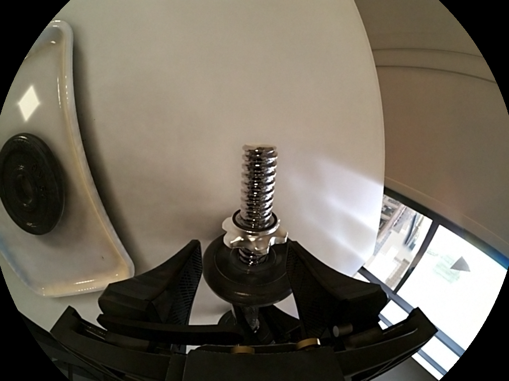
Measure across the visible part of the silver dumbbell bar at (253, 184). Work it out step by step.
Real span ≈ 2.3 cm
Opposite edges: (240, 184), (273, 186)
Span in the image = √((273 - 240)² + (186 - 184)²) = 33 px
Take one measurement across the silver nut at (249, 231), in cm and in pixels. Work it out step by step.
Real span ≈ 5.0 cm
Opposite edges: (225, 230), (287, 235)
Span in the image = √((287 - 225)² + (235 - 230)²) = 62 px
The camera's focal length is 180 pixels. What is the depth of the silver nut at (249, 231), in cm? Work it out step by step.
Distance from the camera = focal length · real span / span in the image = 180 · 5.0 / 62 = 14.5 cm
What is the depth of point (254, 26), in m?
0.119
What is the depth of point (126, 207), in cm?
13.4
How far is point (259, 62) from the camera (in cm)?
13.7
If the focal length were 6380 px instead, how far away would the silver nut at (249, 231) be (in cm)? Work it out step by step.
Distance from the camera = focal length · real span / span in the image = 6380 · 5.0 / 62 = 514.5 cm
